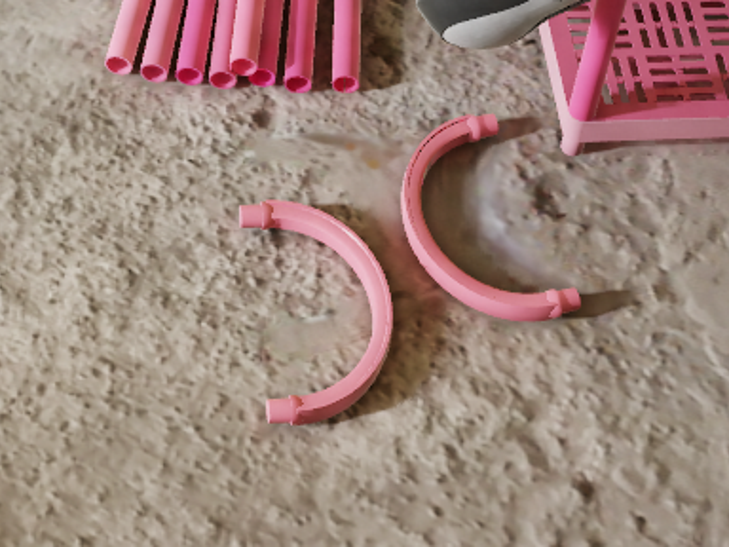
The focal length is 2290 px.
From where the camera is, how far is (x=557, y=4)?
69.06 inches

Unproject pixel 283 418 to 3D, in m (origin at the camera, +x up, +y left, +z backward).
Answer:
(-0.117, 0.065, -1.851)

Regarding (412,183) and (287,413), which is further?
(412,183)

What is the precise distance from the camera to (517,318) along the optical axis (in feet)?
6.380

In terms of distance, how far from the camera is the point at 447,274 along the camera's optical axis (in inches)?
76.57

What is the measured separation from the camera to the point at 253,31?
2.063 meters

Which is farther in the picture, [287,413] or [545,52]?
[545,52]

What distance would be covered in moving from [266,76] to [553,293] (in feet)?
1.136

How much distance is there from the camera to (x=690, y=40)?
2.094 meters

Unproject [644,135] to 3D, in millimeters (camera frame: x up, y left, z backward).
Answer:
(123, -251, -2049)

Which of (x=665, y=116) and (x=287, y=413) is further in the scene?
(x=665, y=116)

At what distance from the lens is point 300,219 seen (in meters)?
1.967

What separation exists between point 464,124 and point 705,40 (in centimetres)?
24.2

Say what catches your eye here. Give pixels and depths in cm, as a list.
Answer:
- pink tube [348,38]: 209.0 cm
- pink curved handle [523,312]: 193.7 cm

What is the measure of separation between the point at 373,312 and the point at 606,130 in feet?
0.929

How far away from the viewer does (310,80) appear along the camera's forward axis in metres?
2.064

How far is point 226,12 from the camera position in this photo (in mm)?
2095

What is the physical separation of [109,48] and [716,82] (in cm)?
54.9
